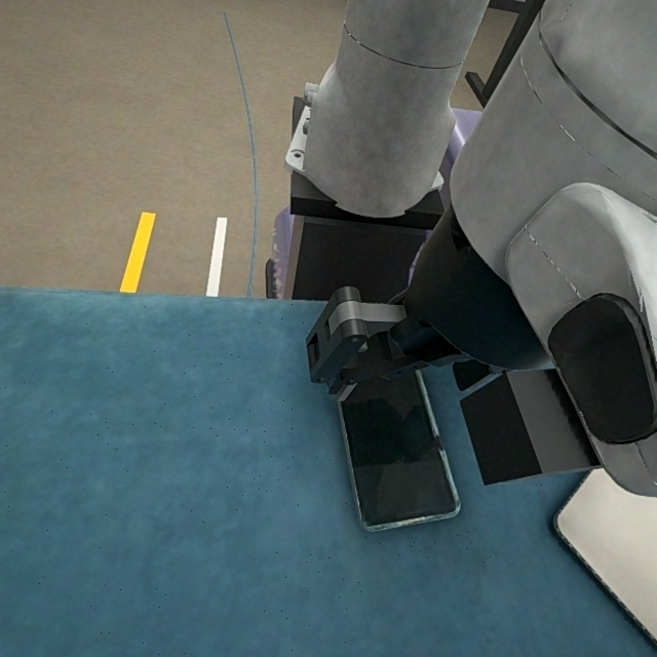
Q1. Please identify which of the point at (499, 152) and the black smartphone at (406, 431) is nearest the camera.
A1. point at (499, 152)

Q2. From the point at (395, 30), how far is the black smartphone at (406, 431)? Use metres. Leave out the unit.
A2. 0.302

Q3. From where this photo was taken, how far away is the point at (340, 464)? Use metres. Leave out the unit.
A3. 0.283

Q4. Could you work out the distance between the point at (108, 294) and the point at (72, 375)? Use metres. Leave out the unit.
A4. 0.076

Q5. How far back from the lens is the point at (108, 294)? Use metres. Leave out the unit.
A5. 0.326

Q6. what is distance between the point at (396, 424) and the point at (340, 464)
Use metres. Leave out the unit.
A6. 0.053

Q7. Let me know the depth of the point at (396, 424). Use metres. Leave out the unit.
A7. 0.298

